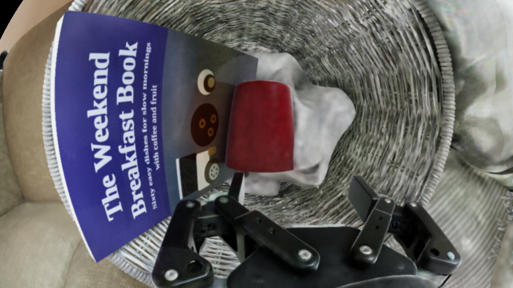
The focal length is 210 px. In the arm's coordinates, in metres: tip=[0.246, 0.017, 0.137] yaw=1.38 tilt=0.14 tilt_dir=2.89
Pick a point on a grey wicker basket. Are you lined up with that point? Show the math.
Grey wicker basket: pixel (247, 36)
Spot straight below the gripper: (291, 165)
Offset right in the picture ~ -0.056 m
Offset up in the picture ~ 0.158 m
Picture right, in the arm's axes = (cos(yaw), sin(yaw)) = (cos(1.38), sin(1.38)) = (0.190, 0.982)
Picture up, in the arm's axes = (-sin(yaw), cos(yaw)) = (-0.982, 0.190)
Move = offset right * picture right + offset up * picture up = -0.056 * (0.190, 0.982) + 0.158 * (-0.982, 0.190) = (-0.166, -0.025) m
Target = tip + move = (0.246, 0.017) + (-0.166, -0.025) = (0.080, -0.008) m
Distance to move = sqrt((-0.166)**2 + (-0.025)**2) = 0.168 m
Lined up (within 0.02 m)? 0.168 >= 0.02, so no
